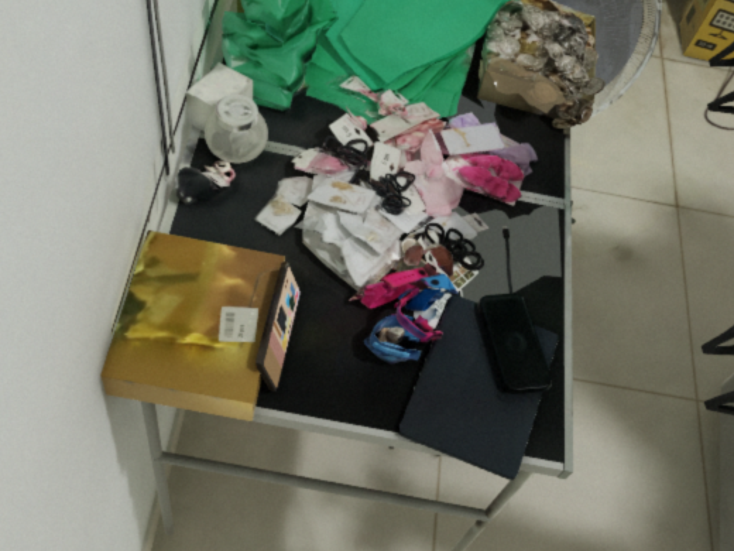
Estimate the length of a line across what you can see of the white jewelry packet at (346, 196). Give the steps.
True span ≈ 8.3 cm
Edges: (317, 187), (369, 203)
Apparent span = √((369 − 317)² + (203 − 187)²) = 54 px
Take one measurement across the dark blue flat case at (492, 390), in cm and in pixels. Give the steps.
True span ≈ 16.1 cm
Edges: (423, 364), (537, 408)
Apparent span = √((537 − 423)² + (408 − 364)²) = 122 px
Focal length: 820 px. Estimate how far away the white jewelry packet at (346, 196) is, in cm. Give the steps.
Depth = focal length × true span / apparent span = 820 × 8.3 / 54 = 126.0 cm
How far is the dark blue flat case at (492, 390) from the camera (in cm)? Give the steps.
Depth = focal length × true span / apparent span = 820 × 16.1 / 122 = 108.2 cm
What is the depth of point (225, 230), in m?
1.18
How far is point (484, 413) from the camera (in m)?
1.08
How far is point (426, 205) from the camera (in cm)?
122.7
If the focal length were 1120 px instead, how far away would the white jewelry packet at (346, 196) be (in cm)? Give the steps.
Depth = focal length × true span / apparent span = 1120 × 8.3 / 54 = 172.1 cm
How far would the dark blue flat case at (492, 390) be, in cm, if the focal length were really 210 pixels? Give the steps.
Depth = focal length × true span / apparent span = 210 × 16.1 / 122 = 27.7 cm
